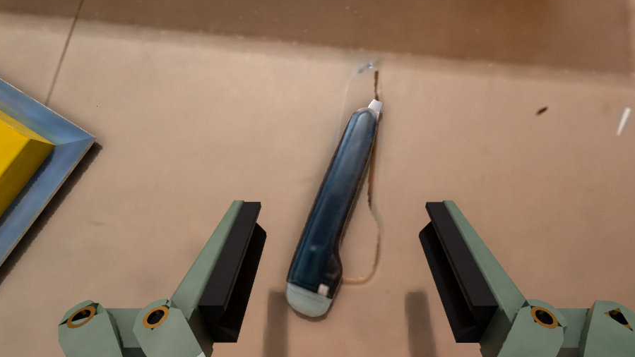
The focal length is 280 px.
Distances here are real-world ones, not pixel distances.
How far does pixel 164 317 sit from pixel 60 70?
0.796ft

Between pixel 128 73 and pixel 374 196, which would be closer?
pixel 374 196

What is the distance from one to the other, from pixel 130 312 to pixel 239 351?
12.4 centimetres

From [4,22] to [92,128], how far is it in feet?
0.388

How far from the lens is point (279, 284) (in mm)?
187

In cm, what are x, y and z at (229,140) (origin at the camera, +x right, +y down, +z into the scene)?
(-6.2, -2.8, 20.5)

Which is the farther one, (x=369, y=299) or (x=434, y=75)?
(x=434, y=75)

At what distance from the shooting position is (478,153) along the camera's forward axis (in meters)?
0.191

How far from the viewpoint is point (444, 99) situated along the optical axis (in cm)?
19.9

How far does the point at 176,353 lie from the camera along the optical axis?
2.69 inches

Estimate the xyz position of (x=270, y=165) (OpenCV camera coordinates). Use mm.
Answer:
(-32, -9, 200)

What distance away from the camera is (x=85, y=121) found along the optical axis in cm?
21.4

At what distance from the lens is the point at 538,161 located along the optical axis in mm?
187

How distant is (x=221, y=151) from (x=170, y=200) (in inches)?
1.90

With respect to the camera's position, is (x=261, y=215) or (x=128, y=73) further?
(x=128, y=73)

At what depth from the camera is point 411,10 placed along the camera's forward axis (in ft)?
0.695

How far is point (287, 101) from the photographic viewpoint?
20.7 cm
